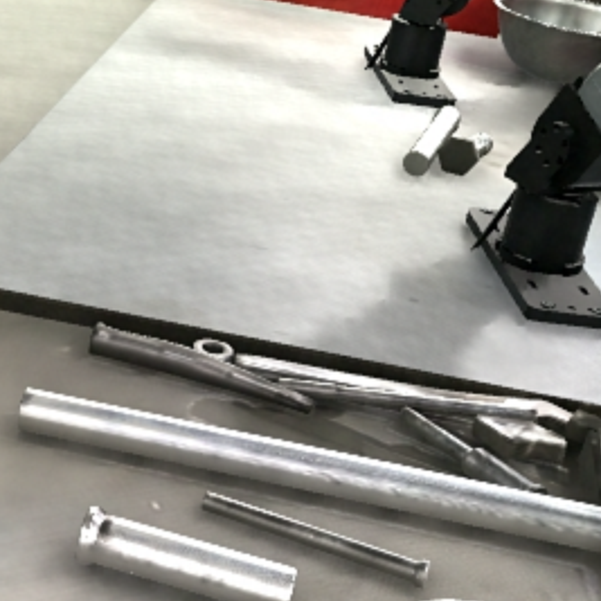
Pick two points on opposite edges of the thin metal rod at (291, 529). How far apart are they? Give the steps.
Real span ≈ 12.6 cm
Endpoints: (202, 500), (427, 575)
Apparent span = √((427 - 202)² + (575 - 500)²) = 237 px
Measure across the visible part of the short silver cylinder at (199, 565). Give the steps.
Real span ≈ 10.8 cm
Endpoints: (81, 533), (292, 590)
Apparent span = √((292 - 81)² + (590 - 533)²) = 219 px
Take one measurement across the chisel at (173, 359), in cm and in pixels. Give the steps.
Real span ≈ 14.6 cm
Endpoints: (90, 337), (308, 396)
Apparent span = √((308 - 90)² + (396 - 337)²) = 226 px
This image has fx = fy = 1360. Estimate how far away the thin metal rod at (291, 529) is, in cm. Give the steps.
Distance = focal length · real span / apparent span = 1360 · 12.6 / 237 = 72.3 cm
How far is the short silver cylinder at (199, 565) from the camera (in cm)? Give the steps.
Distance = focal length · real span / apparent span = 1360 · 10.8 / 219 = 67.1 cm
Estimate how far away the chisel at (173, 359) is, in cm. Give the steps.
Distance = focal length · real span / apparent span = 1360 · 14.6 / 226 = 87.9 cm
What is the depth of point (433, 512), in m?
0.769
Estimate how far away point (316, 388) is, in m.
0.882
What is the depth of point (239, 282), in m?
1.003
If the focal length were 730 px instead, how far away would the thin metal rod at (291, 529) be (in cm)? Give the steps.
Distance = focal length · real span / apparent span = 730 · 12.6 / 237 = 38.8 cm
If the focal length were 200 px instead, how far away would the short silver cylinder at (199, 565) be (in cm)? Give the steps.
Distance = focal length · real span / apparent span = 200 · 10.8 / 219 = 9.9 cm
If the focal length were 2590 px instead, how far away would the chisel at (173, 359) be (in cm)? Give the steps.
Distance = focal length · real span / apparent span = 2590 · 14.6 / 226 = 167.3 cm
